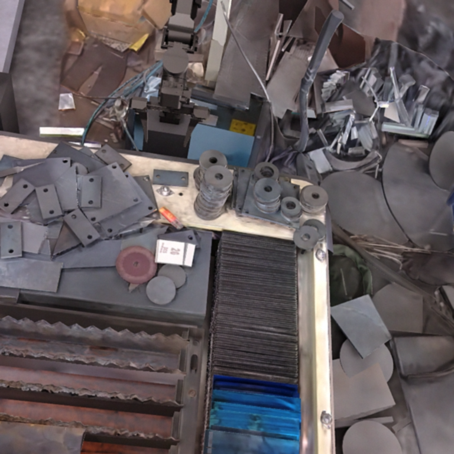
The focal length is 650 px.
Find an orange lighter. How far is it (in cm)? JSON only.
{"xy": [175, 223], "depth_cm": 175.6}
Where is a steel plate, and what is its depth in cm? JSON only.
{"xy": [64, 172], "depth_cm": 176.8}
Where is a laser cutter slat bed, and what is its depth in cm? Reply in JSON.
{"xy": [129, 340], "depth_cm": 162.8}
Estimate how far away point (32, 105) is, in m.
2.978
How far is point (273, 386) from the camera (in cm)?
156.5
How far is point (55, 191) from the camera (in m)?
1.736
